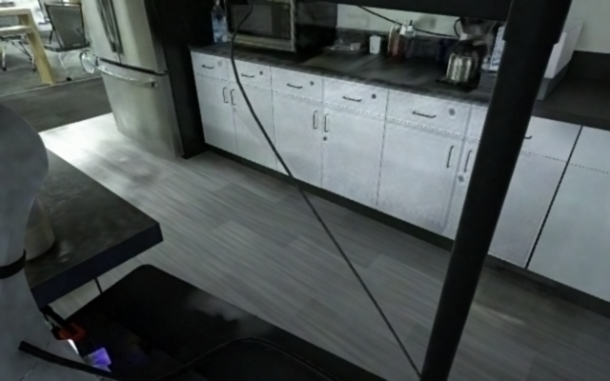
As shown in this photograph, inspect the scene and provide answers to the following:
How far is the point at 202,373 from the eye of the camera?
572 millimetres

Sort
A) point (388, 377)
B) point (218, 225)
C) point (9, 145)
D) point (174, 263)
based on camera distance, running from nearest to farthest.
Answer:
point (9, 145), point (388, 377), point (174, 263), point (218, 225)

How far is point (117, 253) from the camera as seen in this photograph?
0.585m

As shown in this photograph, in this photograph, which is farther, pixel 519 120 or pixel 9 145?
pixel 9 145

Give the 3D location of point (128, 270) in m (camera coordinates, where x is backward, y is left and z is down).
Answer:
(-1.925, 0.909, 0.414)

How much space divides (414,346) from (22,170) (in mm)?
1531

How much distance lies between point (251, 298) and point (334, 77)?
1.200m

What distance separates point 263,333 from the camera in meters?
0.633

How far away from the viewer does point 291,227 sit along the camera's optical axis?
7.318 feet

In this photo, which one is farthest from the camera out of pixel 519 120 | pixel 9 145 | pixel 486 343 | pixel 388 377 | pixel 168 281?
pixel 486 343

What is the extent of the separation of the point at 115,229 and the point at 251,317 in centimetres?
27.3

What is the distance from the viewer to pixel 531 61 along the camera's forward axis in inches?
11.09

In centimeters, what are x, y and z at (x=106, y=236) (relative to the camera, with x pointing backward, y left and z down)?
(-59.5, 31.6, 7.3)

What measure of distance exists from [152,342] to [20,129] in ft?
1.356

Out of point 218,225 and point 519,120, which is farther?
point 218,225

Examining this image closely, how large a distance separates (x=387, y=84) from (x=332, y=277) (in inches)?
38.76

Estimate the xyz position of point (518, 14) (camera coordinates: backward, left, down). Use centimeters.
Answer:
(-27.3, -15.6, -12.8)

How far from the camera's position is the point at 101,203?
67.9cm

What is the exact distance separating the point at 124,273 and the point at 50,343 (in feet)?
5.431

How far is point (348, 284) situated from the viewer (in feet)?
6.004

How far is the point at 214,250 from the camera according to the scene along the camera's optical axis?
205.3 centimetres

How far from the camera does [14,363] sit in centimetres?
35.7

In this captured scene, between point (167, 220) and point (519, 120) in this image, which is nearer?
point (519, 120)
